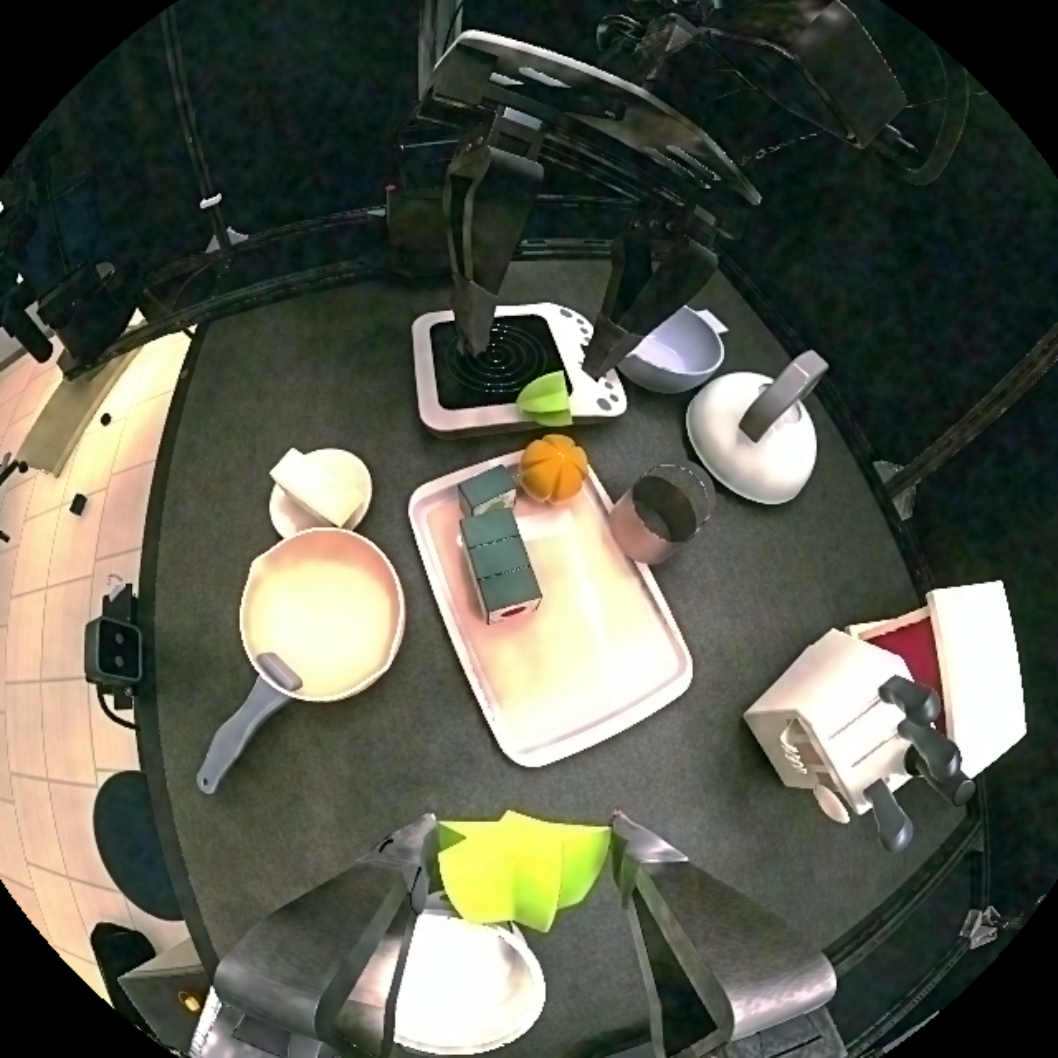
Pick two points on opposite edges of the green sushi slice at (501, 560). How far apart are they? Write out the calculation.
Physical size ≈ 3.8 cm
Opposite edges: (470, 571), (527, 552)
Size in the image = √((527 − 470)² + (571 − 552)²) = 60 px
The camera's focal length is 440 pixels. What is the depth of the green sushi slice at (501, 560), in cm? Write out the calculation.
Depth = focal length × physical size ÷ size in the image = 440 × 3.8 ÷ 60 = 27.9 cm
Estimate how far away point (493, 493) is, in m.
0.295
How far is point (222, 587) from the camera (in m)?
0.283
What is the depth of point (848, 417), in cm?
41.9
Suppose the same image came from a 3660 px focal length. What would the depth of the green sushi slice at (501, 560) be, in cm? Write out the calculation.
Depth = focal length × physical size ÷ size in the image = 3660 × 3.8 ÷ 60 = 231.8 cm
